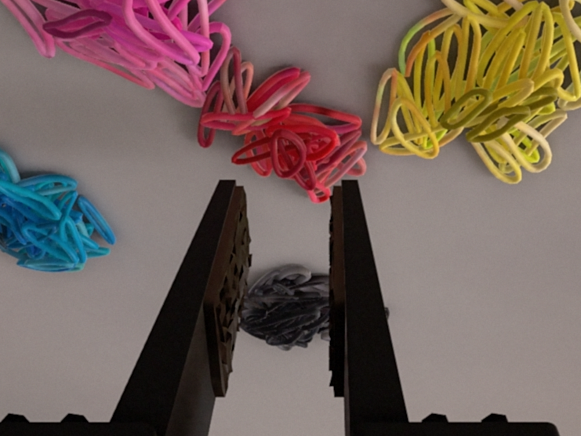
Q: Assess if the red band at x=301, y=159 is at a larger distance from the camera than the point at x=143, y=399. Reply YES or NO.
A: YES
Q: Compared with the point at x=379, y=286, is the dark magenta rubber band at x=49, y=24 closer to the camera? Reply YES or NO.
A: NO
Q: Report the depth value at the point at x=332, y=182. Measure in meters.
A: 0.194 meters
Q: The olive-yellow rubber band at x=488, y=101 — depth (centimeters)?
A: 14.9 centimeters
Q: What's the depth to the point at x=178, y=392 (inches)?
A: 3.8 inches
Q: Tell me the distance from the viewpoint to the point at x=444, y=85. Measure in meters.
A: 0.159 meters
